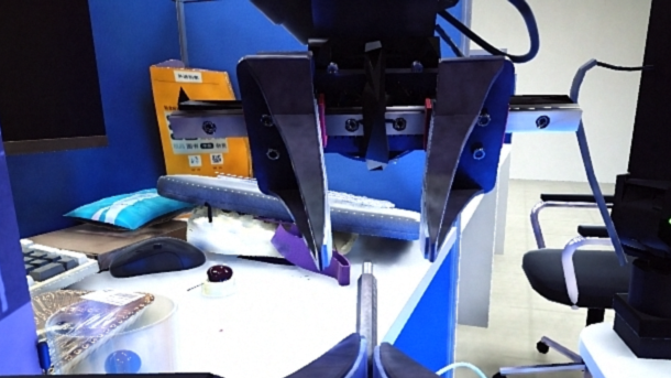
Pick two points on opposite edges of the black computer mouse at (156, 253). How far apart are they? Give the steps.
True size ~ 4.9 cm
Opposite edges: (154, 238), (159, 273)
Size in pixels = sqrt((159 - 154)**2 + (273 - 238)**2) = 35 px
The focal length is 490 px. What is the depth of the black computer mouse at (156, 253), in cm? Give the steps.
Distance from the camera = focal length * true size / size in pixels = 490 * 4.9 / 35 = 68.6 cm
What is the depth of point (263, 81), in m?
0.177
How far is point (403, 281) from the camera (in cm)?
64.7
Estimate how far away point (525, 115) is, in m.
0.200
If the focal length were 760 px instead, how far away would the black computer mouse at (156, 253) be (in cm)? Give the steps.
Distance from the camera = focal length * true size / size in pixels = 760 * 4.9 / 35 = 106.4 cm
